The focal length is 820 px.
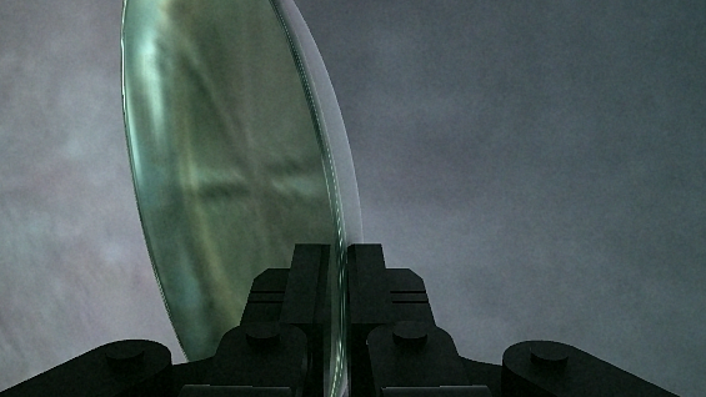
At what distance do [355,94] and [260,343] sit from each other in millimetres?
154

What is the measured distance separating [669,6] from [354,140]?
0.104 metres

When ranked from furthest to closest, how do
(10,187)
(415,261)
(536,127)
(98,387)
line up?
(10,187) > (415,261) > (536,127) > (98,387)

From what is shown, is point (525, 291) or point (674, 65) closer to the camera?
point (674, 65)

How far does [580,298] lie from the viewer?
0.234 metres

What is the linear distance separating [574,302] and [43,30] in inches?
9.43

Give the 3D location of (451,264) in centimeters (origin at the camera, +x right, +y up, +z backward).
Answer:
(3.1, -2.0, -25.6)

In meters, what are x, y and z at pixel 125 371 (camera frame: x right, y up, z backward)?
(-0.029, -0.022, -0.106)

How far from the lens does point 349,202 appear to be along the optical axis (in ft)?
0.502

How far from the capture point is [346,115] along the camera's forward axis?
261 mm

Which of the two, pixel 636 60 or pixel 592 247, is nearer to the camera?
pixel 636 60

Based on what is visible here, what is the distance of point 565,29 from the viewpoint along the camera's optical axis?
21.2 cm

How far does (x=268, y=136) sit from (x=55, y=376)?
106 mm

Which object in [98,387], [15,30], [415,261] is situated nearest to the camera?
[98,387]

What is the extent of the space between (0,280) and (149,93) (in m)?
0.224

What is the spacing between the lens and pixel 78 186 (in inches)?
14.15

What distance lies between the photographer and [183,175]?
0.260 m

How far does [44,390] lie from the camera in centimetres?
10.1

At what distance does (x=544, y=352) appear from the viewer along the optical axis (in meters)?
0.108

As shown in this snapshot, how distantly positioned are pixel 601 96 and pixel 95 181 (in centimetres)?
22.4

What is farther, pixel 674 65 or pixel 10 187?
pixel 10 187

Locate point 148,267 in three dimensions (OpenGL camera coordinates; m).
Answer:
(-0.088, -0.030, -0.349)

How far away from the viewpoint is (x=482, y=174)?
23.9 cm
